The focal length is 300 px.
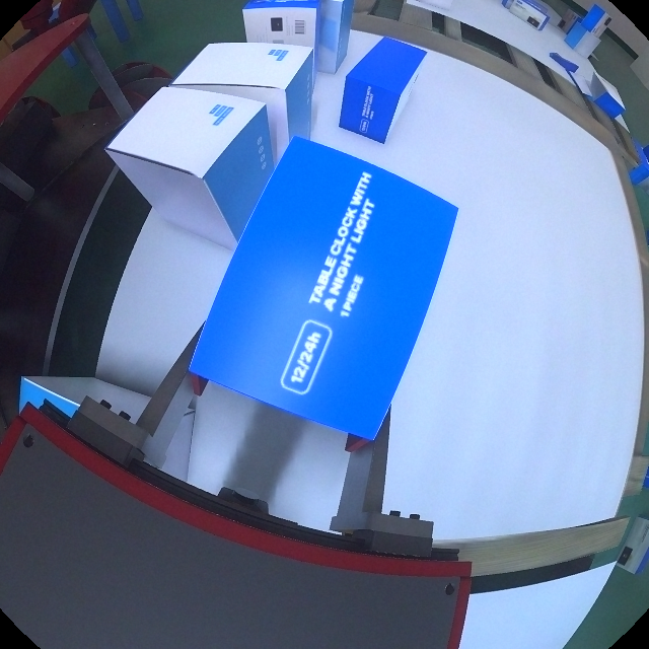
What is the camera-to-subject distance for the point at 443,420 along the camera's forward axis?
12.27 inches

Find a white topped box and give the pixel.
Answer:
[204, 160]

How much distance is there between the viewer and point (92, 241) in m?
0.420

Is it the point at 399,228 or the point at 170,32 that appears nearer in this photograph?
the point at 399,228

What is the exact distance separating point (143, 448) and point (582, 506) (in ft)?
1.981

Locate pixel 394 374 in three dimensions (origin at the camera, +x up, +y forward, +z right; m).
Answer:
(-0.018, 0.102, 0.025)

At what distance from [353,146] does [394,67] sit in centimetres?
13.4

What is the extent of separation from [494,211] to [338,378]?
400 millimetres

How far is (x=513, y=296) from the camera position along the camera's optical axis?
0.342 meters

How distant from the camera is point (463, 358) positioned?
0.324 m

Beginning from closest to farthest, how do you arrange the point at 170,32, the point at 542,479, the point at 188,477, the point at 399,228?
the point at 399,228
the point at 188,477
the point at 542,479
the point at 170,32

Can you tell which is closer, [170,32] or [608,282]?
[608,282]

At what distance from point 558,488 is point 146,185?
656mm

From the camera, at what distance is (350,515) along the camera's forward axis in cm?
9.1

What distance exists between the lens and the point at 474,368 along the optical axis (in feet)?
1.060

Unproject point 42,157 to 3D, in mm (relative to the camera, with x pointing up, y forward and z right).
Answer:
(276, 274, -467)

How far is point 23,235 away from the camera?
0.252 m

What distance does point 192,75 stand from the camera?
0.198 metres
